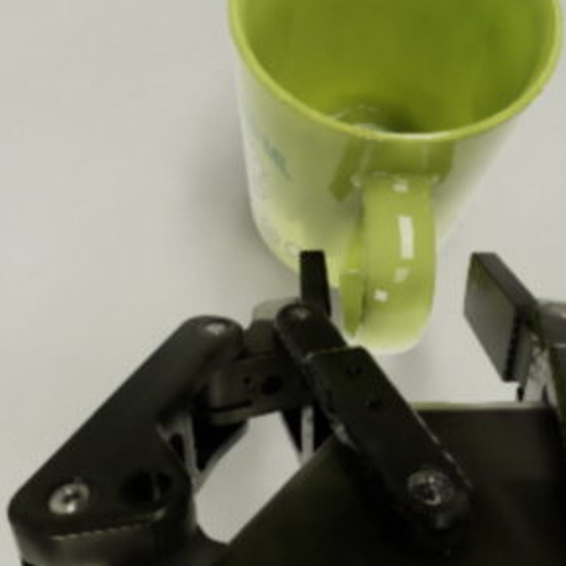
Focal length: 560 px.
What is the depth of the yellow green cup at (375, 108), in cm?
14.1
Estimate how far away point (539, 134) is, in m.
0.245
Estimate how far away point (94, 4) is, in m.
0.262
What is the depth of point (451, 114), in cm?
21.2
